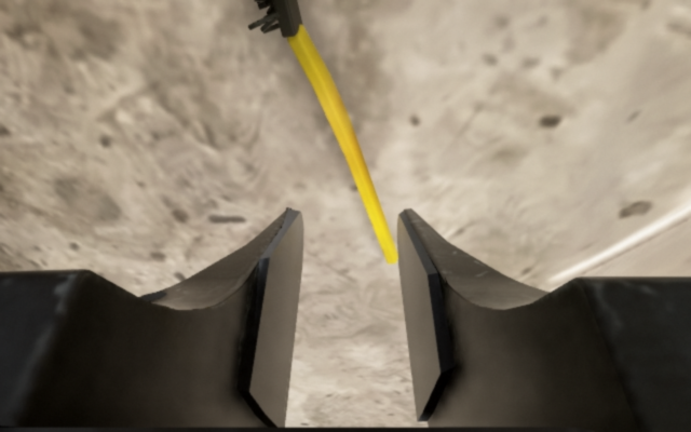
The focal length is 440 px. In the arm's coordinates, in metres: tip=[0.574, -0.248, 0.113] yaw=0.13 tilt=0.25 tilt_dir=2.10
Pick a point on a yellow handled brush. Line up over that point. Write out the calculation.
Yellow handled brush: at (276, 12)
Going straight down, the gripper lands at: (360, 123)
Offset right in the image ≈ -0.027 m
Offset up in the image ≈ 0.048 m
Image right, in the arm's axes = (cos(yaw), sin(yaw)) = (cos(0.13), sin(0.13)) = (0.992, 0.130)
Image up, in the arm's axes = (-sin(yaw), cos(yaw)) = (-0.130, 0.992)
Move = offset right × image right + offset up × image up = -0.027 × (0.992, 0.130) + 0.048 × (-0.130, 0.992) = (-0.033, 0.044) m
New position = tip + move = (0.574, -0.248) + (-0.033, 0.044) = (0.541, -0.204) m
Distance to move = √((-0.033)² + 0.044²) = 0.055 m
Lined up already (within 0.02 m)? 0.055 ≥ 0.02, so no
